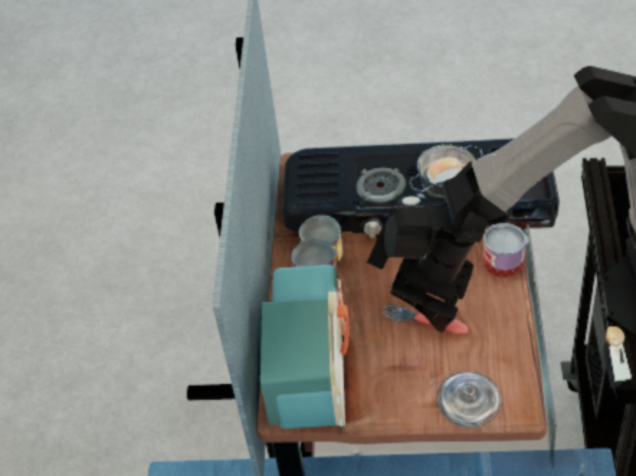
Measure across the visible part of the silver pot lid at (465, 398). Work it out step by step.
Real size ≈ 9.2 cm
Edges: (436, 401), (500, 396)
Size in pixels = √((500 − 436)² + (401 − 396)²) = 64 px
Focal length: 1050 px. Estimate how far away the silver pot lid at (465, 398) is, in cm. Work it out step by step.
Distance from the camera = focal length × real size ÷ size in pixels = 1050 × 9.2 ÷ 64 = 150.9 cm
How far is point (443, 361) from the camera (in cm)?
156.2
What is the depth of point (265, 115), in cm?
179.8
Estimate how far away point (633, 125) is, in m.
1.307
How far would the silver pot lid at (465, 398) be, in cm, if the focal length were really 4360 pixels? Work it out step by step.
Distance from the camera = focal length × real size ÷ size in pixels = 4360 × 9.2 ÷ 64 = 626.8 cm
